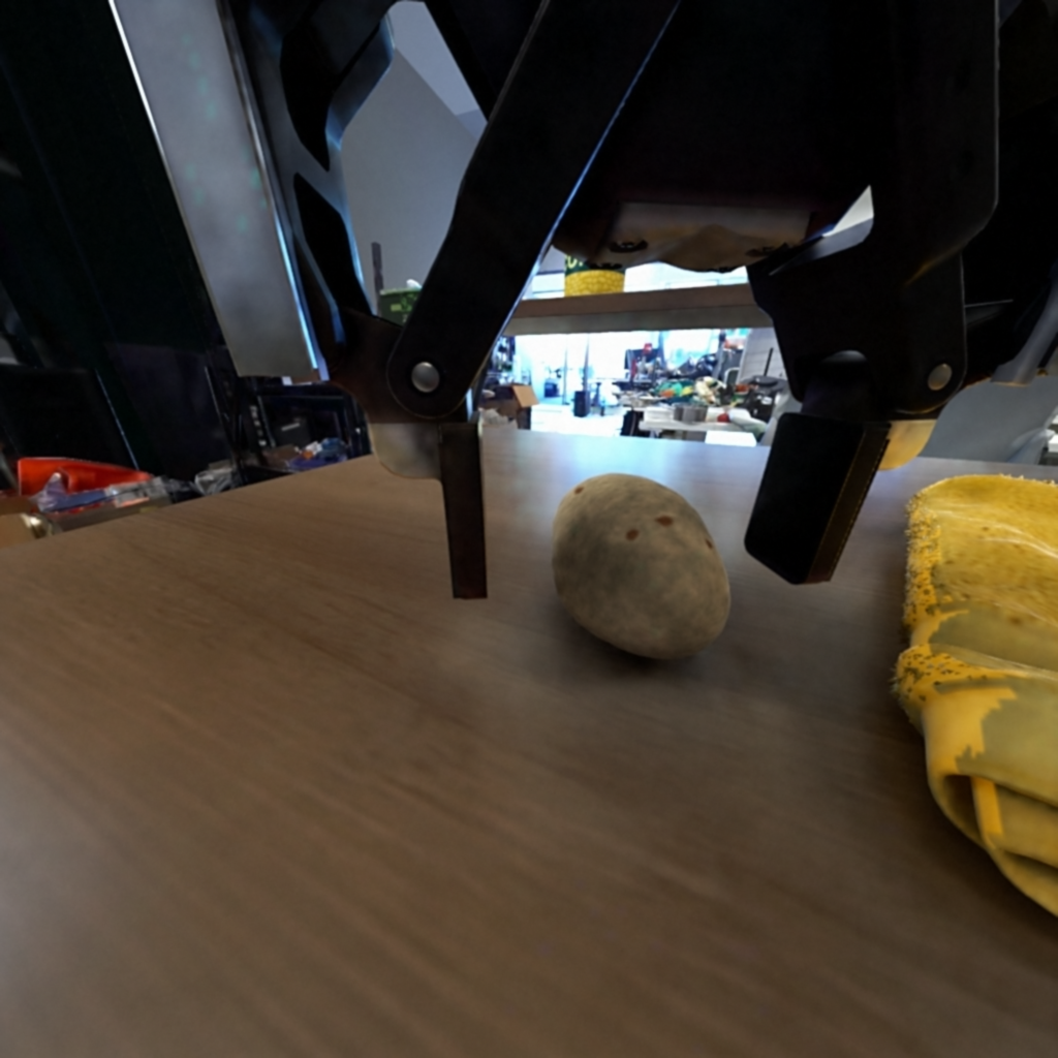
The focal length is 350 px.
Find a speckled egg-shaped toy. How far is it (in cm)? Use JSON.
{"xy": [671, 591], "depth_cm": 6.9}
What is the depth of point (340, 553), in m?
0.14
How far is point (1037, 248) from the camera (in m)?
0.06
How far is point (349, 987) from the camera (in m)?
0.04
